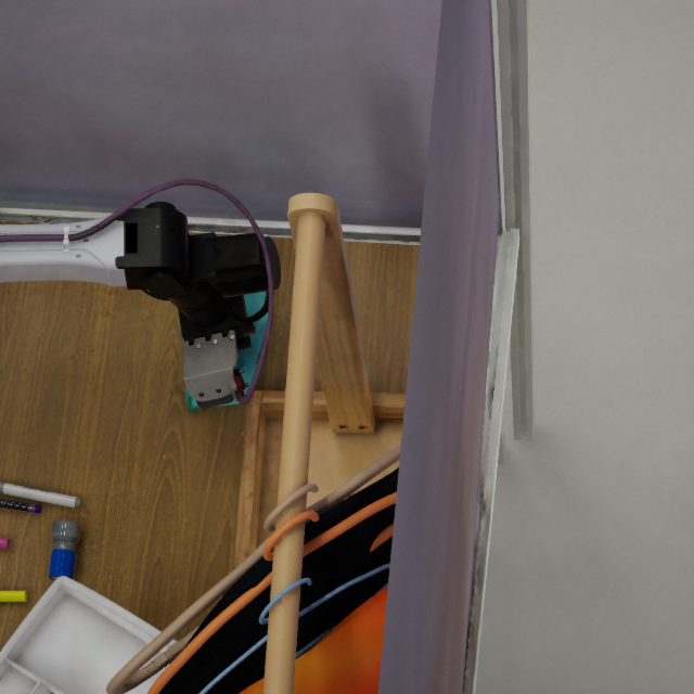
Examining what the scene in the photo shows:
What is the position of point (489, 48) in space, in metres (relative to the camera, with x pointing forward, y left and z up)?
(2.104, -0.145, 0.305)

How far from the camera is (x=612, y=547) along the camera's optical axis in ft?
10.085

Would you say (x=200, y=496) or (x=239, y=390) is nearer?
(x=239, y=390)

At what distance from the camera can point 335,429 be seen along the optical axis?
2.350 meters

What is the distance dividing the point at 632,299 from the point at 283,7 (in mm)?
1270

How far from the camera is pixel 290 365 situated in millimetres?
1795

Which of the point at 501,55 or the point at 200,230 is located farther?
the point at 200,230

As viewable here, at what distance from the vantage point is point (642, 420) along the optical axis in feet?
10.324

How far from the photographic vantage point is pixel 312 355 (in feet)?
5.901

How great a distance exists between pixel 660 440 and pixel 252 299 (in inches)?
36.77

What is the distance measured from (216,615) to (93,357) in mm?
694

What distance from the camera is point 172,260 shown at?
209.4 cm

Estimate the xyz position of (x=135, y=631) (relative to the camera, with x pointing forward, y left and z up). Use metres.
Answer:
(2.062, 0.212, -0.284)

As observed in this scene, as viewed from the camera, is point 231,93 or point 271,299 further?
point 231,93

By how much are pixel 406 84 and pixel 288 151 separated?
223 mm

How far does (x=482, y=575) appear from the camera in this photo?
2305 millimetres

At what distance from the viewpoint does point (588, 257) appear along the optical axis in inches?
128.33
